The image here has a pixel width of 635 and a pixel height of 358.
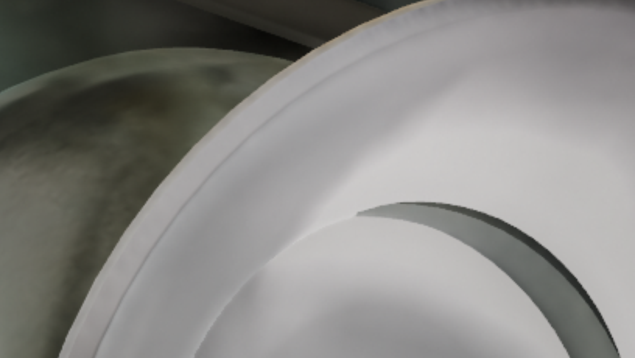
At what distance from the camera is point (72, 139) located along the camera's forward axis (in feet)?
0.619

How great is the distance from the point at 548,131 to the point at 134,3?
13.4 cm

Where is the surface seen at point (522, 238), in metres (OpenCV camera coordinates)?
(0.027, 0.008, 0.179)

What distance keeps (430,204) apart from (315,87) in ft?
0.165

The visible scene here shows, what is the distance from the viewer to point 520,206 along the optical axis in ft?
0.565

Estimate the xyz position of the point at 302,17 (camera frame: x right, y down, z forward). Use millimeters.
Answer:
(-3, -33, 282)

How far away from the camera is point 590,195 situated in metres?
0.169

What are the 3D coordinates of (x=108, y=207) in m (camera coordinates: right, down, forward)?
(-0.027, 0.004, 0.176)

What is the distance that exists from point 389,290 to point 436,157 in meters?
0.032

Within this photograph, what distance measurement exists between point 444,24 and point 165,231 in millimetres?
34

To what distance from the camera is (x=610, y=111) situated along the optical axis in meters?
0.160

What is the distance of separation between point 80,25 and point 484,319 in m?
0.118

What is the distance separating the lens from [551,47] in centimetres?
14.6

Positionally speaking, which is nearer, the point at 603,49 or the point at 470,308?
the point at 603,49

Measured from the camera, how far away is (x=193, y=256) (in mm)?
146

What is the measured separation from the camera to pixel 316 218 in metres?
0.161

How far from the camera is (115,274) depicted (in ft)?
0.384

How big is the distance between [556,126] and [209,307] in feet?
0.153

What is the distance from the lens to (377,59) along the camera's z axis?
13.1 centimetres
